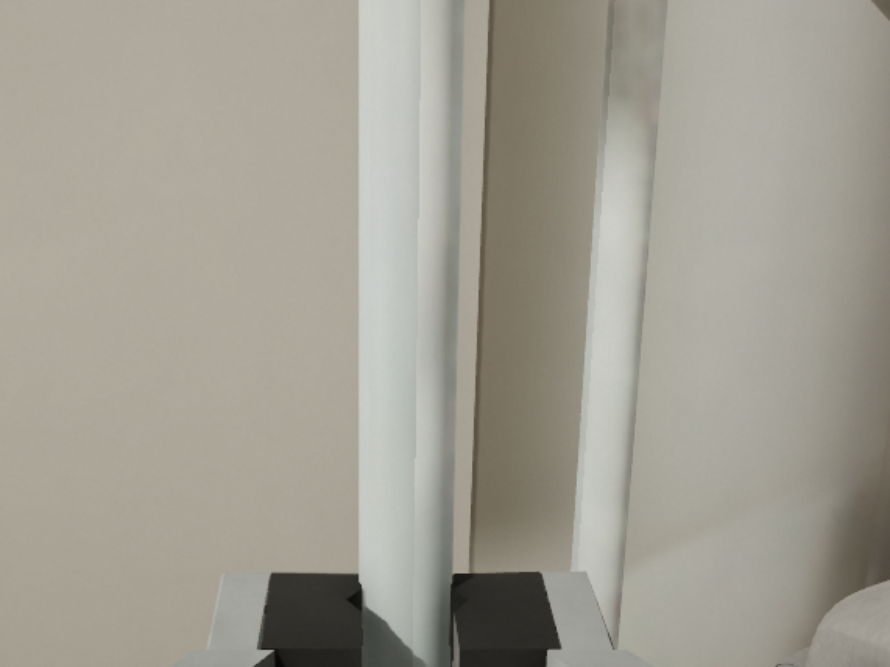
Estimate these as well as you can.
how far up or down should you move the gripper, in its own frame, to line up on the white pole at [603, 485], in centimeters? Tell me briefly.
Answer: It's 2.5 centimeters down.
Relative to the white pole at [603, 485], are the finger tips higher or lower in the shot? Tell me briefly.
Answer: The finger tips are lower in the shot.
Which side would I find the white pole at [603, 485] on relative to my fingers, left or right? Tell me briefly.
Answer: Right, I think.
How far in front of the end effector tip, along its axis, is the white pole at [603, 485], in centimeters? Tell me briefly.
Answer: Estimated 8.7 centimeters.
